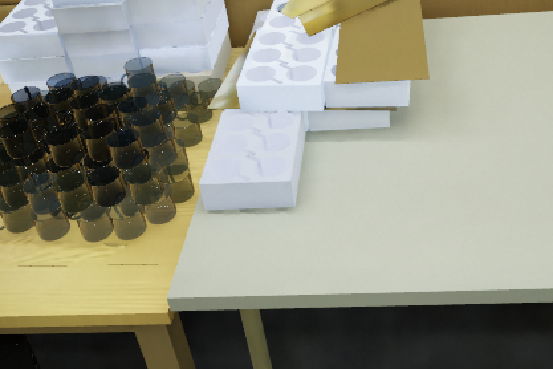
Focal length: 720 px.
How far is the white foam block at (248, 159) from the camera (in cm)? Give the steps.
Actual size ≈ 15.8 cm
Endpoints: (207, 159), (300, 161)
Apparent size = √((300 − 207)² + (161 − 159)²) = 93 px
Depth = focal length × actual size ÷ apparent size = 720 × 15.8 ÷ 93 = 122.3 cm
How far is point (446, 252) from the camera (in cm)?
105.2
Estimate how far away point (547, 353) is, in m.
1.804
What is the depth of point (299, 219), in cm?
114.4
